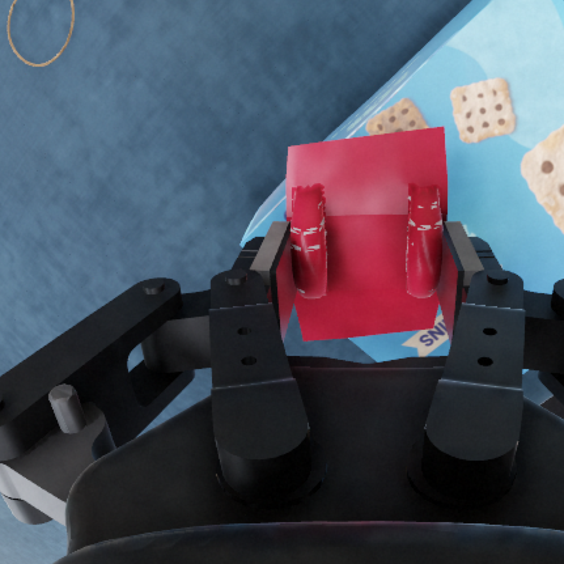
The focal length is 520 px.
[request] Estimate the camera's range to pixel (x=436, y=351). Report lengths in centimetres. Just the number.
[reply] 22.4
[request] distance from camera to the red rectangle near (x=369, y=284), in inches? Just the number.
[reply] 6.4
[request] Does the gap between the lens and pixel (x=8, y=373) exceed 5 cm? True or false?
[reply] True.
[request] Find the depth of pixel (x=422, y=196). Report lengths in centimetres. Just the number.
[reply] 14.3
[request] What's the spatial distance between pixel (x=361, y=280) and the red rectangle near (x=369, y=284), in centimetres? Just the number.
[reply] 0.3
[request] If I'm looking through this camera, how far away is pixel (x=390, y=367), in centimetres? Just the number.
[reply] 8.9
